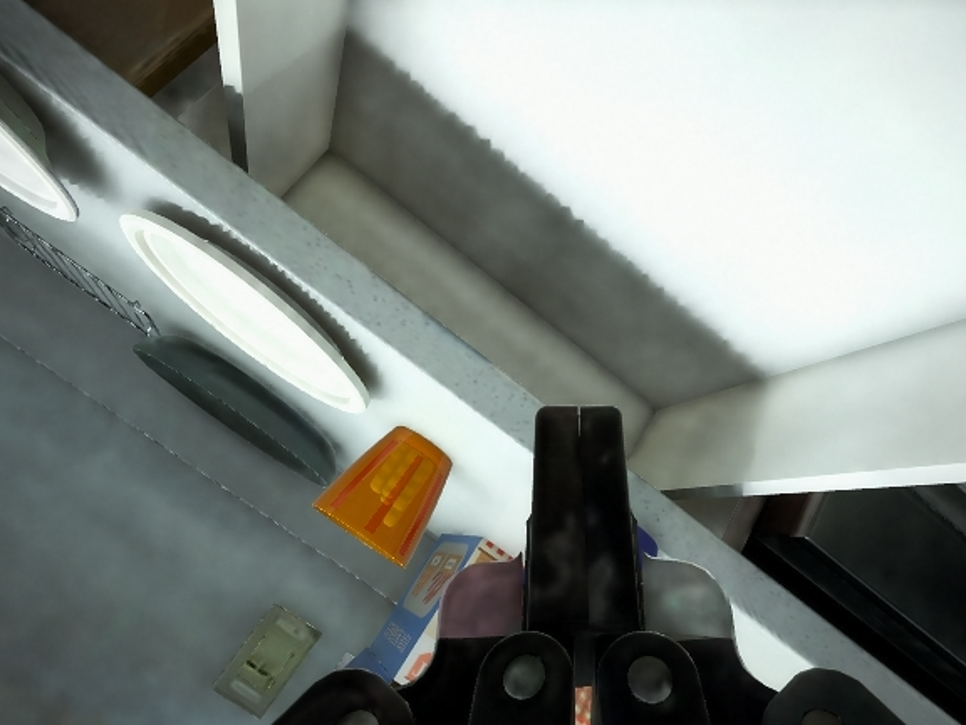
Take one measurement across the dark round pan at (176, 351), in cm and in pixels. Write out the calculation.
Physical span ~ 23.1 cm
Opposite edges: (148, 337), (336, 471)
Apparent span = sqrt((336 - 148)**2 + (471 - 337)**2) = 231 px
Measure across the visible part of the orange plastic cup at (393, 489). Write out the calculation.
Physical span ~ 6.5 cm
Opposite edges: (354, 463), (431, 515)
Apparent span = sqrt((431 - 354)**2 + (515 - 463)**2) = 93 px
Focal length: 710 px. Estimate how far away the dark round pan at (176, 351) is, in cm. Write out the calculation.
Depth = focal length * physical span / apparent span = 710 * 23.1 / 231 = 71.0 cm
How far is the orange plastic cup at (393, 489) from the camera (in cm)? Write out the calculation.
Depth = focal length * physical span / apparent span = 710 * 6.5 / 93 = 49.6 cm
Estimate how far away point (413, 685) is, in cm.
8.5
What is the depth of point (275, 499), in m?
0.922
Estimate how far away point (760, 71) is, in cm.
31.3
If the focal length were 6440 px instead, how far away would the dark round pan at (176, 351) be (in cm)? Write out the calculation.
Depth = focal length * physical span / apparent span = 6440 * 23.1 / 231 = 644.0 cm
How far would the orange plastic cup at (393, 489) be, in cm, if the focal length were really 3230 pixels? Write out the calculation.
Depth = focal length * physical span / apparent span = 3230 * 6.5 / 93 = 225.8 cm
